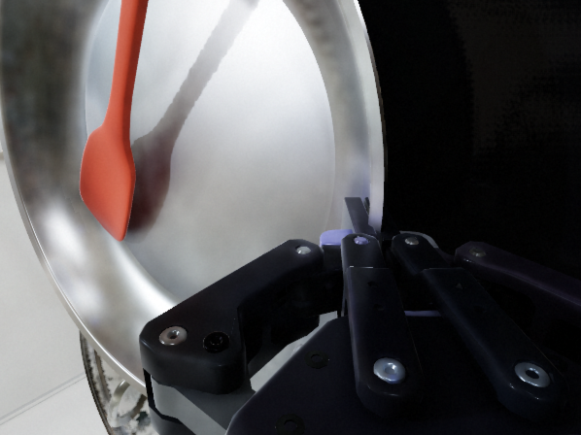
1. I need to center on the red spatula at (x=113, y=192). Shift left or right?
Left.
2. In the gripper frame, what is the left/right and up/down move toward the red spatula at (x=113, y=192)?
Left 154mm / down 33mm.
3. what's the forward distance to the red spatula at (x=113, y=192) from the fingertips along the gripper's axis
About 109mm.
